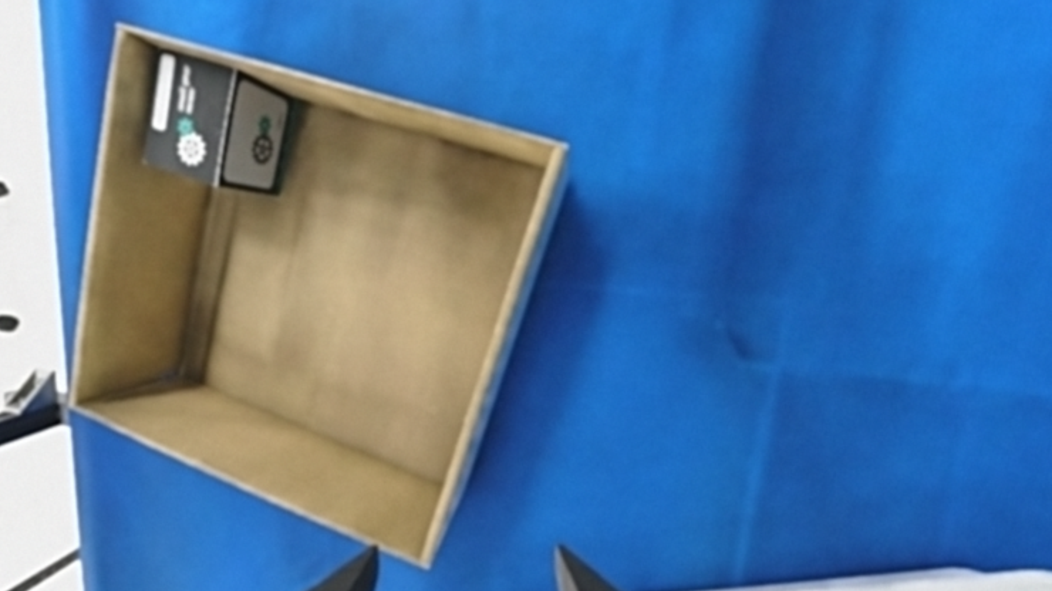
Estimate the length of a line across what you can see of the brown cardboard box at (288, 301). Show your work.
True size ≈ 21.6 cm
Endpoints: (239, 487), (346, 85)
Apparent size = √((346 − 239)² + (487 − 85)²) = 416 px
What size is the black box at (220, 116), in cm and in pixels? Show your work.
True size ≈ 5.8 cm
Endpoints: (207, 183), (230, 66)
Apparent size = √((230 − 207)² + (183 − 66)²) = 119 px
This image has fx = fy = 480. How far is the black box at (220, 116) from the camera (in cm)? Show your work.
Depth = focal length × true size ÷ apparent size = 480 × 5.8 ÷ 119 = 23.4 cm
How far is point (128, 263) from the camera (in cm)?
27.4
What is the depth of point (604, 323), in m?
0.27
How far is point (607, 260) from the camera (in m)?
0.26
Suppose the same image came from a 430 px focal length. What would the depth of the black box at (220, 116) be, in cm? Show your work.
Depth = focal length × true size ÷ apparent size = 430 × 5.8 ÷ 119 = 21.0 cm
